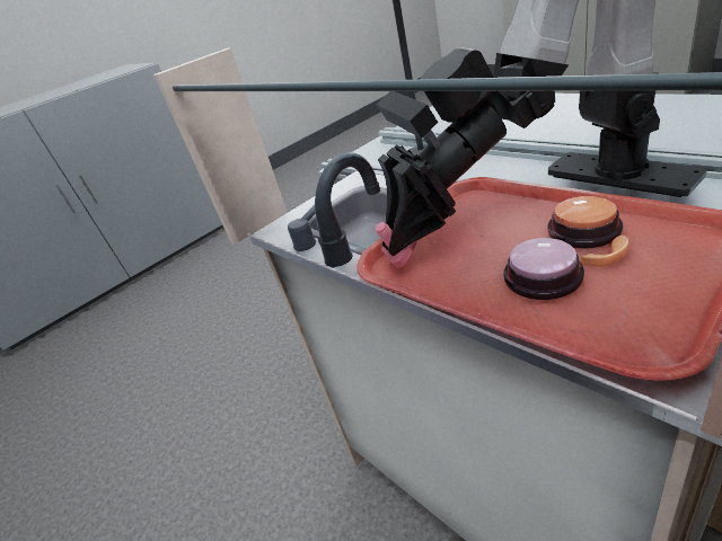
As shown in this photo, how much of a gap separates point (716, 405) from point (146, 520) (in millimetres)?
1371

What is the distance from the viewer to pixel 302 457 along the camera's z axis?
4.275 feet

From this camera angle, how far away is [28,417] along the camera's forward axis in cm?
171.1

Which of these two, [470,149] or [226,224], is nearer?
[470,149]

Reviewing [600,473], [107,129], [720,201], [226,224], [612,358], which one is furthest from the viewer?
[107,129]

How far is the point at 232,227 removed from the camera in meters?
0.804

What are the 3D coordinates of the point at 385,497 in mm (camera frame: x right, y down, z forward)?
(60, 566, 1153)

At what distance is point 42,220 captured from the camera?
200.9cm

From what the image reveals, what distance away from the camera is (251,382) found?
1591mm

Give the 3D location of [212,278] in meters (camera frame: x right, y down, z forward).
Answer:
(-0.712, 0.041, 2.225)

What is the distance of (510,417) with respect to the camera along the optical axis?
0.583m

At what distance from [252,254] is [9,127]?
3.595ft

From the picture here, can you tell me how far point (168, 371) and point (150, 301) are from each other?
0.571 m

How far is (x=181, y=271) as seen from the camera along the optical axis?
2.363m

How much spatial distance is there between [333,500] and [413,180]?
94.9 cm

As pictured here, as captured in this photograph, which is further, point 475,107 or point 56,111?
point 56,111

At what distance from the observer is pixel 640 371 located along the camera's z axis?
0.398 meters
